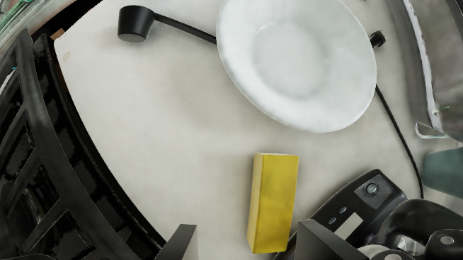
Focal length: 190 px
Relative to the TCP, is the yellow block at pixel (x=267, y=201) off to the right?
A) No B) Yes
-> B)
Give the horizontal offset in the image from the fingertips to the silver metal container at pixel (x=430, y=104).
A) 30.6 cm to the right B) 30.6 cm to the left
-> A)
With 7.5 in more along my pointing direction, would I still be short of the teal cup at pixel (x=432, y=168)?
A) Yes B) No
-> B)
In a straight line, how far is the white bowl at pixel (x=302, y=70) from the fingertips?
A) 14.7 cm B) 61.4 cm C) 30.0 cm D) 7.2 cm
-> A)
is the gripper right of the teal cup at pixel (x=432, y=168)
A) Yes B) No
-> B)
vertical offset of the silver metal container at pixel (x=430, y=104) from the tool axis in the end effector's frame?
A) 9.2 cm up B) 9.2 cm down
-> A)
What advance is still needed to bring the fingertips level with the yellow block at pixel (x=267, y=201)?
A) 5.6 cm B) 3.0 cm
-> A)
